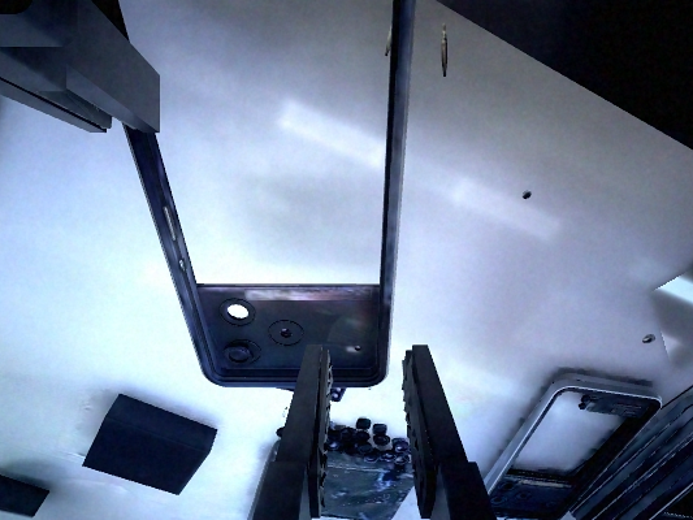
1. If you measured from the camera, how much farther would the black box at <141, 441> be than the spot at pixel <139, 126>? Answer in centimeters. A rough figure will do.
about 19 cm
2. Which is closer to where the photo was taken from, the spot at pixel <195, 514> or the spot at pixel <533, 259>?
the spot at pixel <533, 259>
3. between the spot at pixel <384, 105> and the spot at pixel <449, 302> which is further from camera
the spot at pixel <449, 302>
